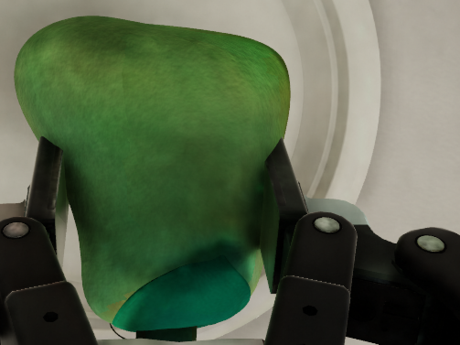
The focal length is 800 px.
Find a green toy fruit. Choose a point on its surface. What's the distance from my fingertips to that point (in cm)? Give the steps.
Where the fingertips would meet: pixel (160, 161), depth ≈ 20.3 cm
Green toy fruit: pixel (187, 163), depth ≈ 17.0 cm
Forward = object depth - fingertip depth = 17.0 - 20.3 = -3.3 cm
Right of the fingertips ≈ 0.4 cm
Down from the fingertips ≈ -0.1 cm
Straight-line distance = √(forward² + right² + down²) = √((-3.3)² + 0.4² + (-0.1)²) = 3.3 cm
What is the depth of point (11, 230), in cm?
15.5
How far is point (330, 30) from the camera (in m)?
0.263
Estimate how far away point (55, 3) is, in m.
0.266
